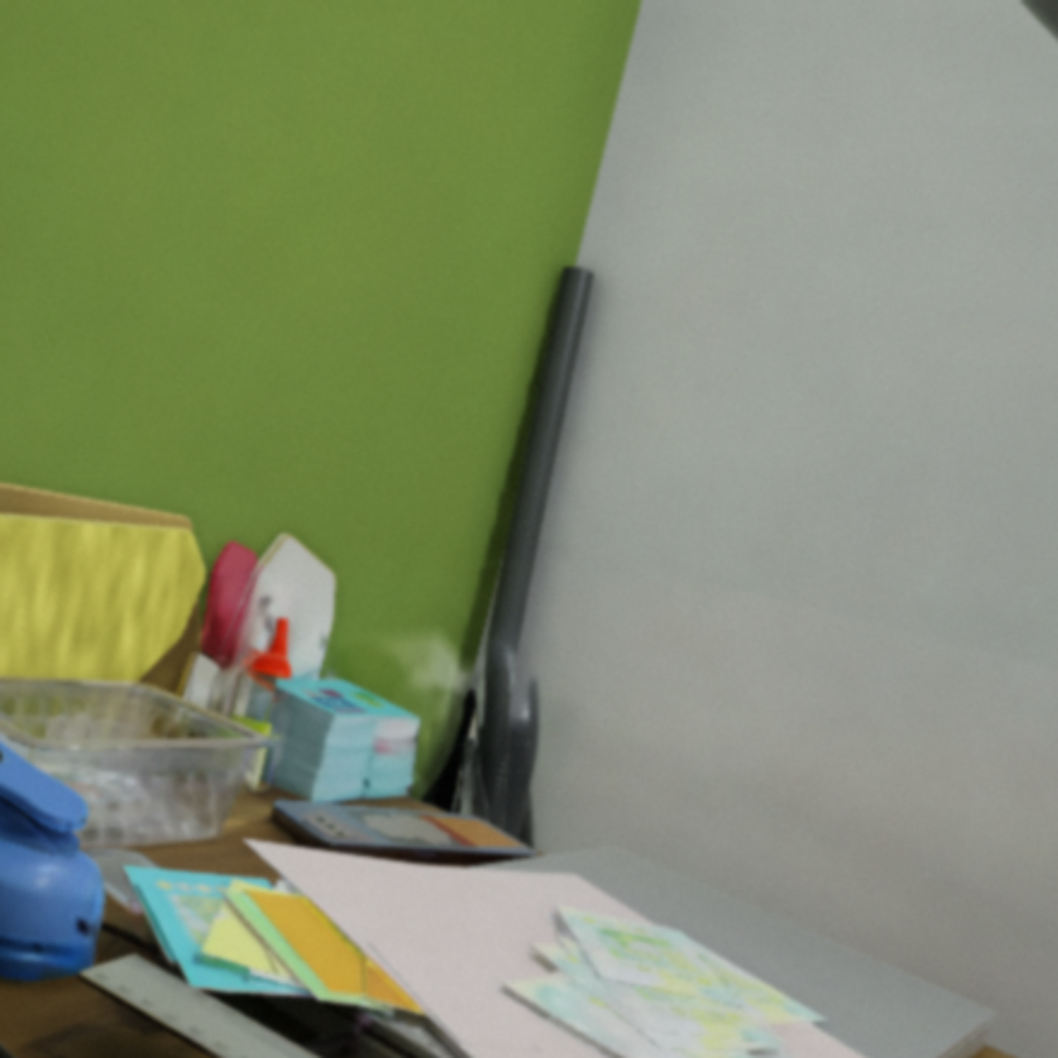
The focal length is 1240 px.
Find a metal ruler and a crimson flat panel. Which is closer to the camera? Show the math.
Metal ruler: pixel (229, 1027), depth ~ 40.1 cm
Crimson flat panel: pixel (224, 580), depth ~ 79.1 cm
Comparison: 40.1 < 79.1
Closer: metal ruler
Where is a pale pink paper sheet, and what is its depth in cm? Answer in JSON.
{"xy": [458, 948], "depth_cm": 52.7}
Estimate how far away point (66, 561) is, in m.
0.691
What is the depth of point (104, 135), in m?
0.655
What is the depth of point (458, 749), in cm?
98.4
